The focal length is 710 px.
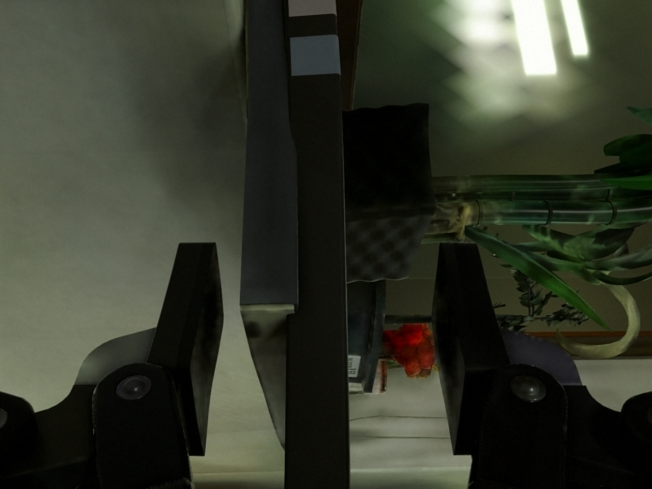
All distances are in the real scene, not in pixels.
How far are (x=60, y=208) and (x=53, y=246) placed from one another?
0.096 ft

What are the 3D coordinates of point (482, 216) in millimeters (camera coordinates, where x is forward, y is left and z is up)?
(354, -78, 14)

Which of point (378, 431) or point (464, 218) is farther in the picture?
point (378, 431)

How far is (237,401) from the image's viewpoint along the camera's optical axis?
0.468 m

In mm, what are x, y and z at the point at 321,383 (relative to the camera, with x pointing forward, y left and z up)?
(116, 1, -23)

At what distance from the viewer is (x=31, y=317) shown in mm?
298

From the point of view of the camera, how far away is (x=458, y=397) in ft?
0.388

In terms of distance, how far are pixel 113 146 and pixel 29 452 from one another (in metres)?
0.099

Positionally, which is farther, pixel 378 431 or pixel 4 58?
pixel 378 431

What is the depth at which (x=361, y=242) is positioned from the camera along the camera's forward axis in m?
0.344

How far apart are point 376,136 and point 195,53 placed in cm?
20.2

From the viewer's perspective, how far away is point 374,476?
928 millimetres

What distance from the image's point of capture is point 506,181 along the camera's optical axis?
36.4cm

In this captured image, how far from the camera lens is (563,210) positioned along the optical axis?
0.353 metres

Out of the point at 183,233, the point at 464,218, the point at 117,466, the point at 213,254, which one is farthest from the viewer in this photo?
the point at 464,218

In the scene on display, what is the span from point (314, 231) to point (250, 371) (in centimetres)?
28.2

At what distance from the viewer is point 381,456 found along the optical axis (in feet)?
2.803

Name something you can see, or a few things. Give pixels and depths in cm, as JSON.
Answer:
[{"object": "book", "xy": [323, 280], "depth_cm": 12.2}, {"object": "bamboo plant", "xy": [379, 181], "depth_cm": 33.2}]
